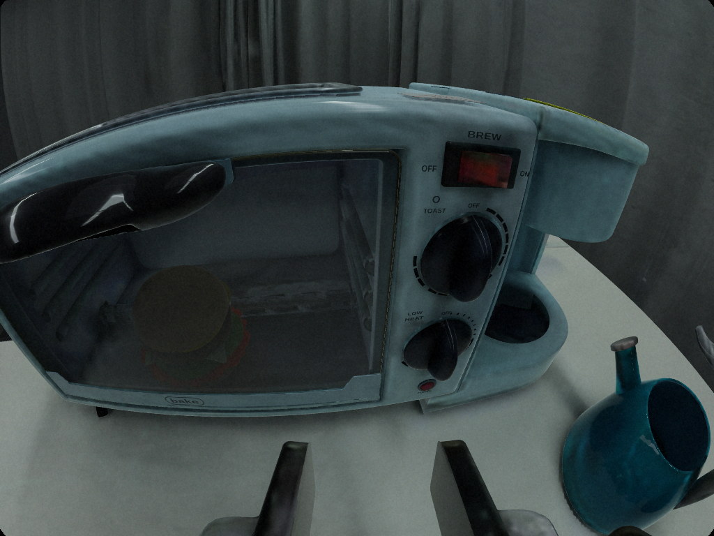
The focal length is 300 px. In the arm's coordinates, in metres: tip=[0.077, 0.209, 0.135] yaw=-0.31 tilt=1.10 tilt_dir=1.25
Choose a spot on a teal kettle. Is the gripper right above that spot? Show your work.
Teal kettle: at (606, 472)
Going straight down, the gripper lands at: (362, 518)
Error right in the picture ≈ 0.152 m
Error up in the picture ≈ -0.010 m, after correcting for the viewing angle (in raw pixels, the point is above the landing spot)
Picture right, in the arm's axes = (cos(yaw), sin(yaw)) = (cos(-0.31), sin(-0.31)) = (0.952, -0.305)
Picture up, in the arm's axes = (-sin(yaw), cos(yaw)) = (0.305, 0.952)
Move = error right · picture right + error up · picture up = 0.152 · (0.952, -0.305) + (-0.010) · (0.305, 0.952) = (0.142, -0.056) m
Goal = tip + move = (0.077, 0.209) + (0.142, -0.056) = (0.219, 0.153) m
Length of the move = √(0.142² + (-0.056)²) = 0.153 m
Lined up (within 0.02 m)? 0.153 ≥ 0.02, so no
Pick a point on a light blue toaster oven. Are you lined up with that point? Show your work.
Light blue toaster oven: at (413, 276)
Going straight down, the gripper lands at: (362, 518)
Error right in the picture ≈ 0.019 m
Error up in the picture ≈ 0.071 m
Picture right, in the arm's axes = (cos(yaw), sin(yaw)) = (cos(-0.31), sin(-0.31)) = (0.952, -0.305)
Picture up, in the arm's axes = (-sin(yaw), cos(yaw)) = (0.305, 0.952)
Move = error right · picture right + error up · picture up = 0.019 · (0.952, -0.305) + 0.071 · (0.305, 0.952) = (0.040, 0.062) m
Goal = tip + move = (0.077, 0.209) + (0.040, 0.062) = (0.117, 0.271) m
Length of the move = √(0.040² + 0.062²) = 0.074 m
Lined up (within 0.02 m)? 0.074 ≥ 0.02, so no
